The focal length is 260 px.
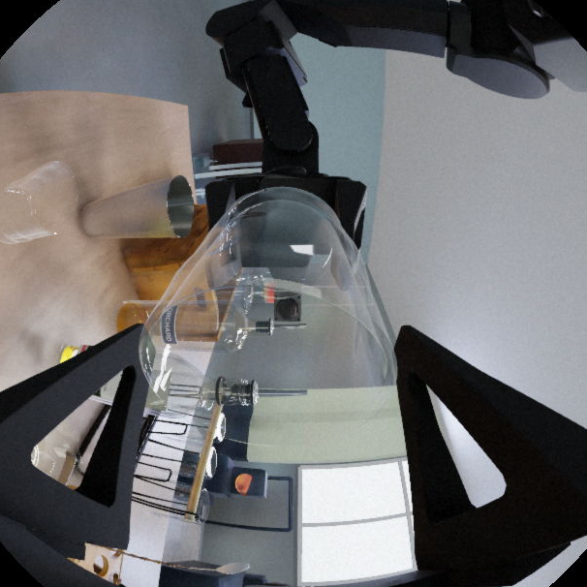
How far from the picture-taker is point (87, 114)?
0.24 m

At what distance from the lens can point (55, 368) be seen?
0.04 meters

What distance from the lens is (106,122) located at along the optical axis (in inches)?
11.42

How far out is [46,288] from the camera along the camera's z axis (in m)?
0.23

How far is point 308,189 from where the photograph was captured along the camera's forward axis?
0.17 m

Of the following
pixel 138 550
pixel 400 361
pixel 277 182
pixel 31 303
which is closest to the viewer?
pixel 400 361

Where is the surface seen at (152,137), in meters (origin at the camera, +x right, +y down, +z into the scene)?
(-0.304, -0.339, 0.443)

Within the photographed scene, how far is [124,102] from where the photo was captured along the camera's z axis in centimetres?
31.9

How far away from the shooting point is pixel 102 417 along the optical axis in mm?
298

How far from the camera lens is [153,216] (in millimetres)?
271

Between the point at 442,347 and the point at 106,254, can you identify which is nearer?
the point at 442,347

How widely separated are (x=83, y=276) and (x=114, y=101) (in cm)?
30.6

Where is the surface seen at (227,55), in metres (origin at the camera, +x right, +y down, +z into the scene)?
(-0.087, -0.310, 0.236)

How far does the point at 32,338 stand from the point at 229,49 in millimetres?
434

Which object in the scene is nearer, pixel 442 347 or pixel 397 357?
pixel 442 347

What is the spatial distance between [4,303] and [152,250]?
0.31 meters
